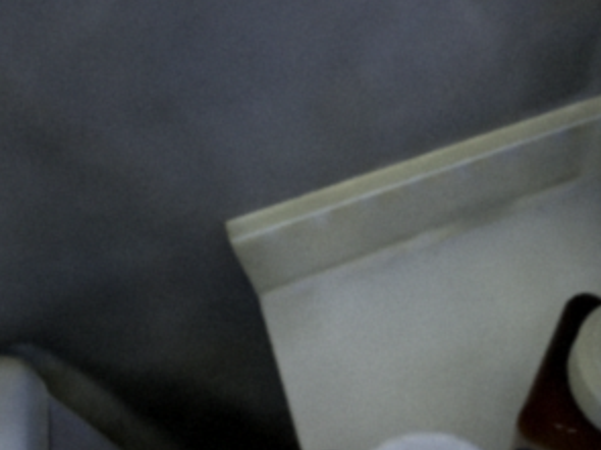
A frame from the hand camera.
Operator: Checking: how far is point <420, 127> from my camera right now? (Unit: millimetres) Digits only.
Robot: 284
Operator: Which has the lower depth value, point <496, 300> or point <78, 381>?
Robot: point <496, 300>
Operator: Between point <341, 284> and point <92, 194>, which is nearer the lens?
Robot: point <92, 194>
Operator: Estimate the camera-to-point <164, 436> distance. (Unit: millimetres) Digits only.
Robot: 478
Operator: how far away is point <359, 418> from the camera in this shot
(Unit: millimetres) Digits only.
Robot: 300
